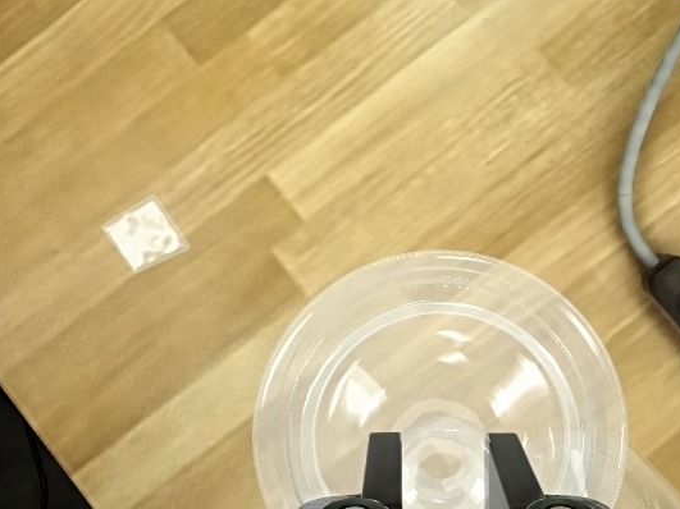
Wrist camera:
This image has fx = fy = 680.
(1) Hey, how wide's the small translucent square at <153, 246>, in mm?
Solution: 27 millimetres
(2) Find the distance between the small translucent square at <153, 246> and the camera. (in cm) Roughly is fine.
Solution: 29 centimetres
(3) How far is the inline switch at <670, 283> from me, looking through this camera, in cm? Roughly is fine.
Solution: 28 centimetres
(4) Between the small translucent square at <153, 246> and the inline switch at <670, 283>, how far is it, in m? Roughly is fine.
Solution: 0.22 metres
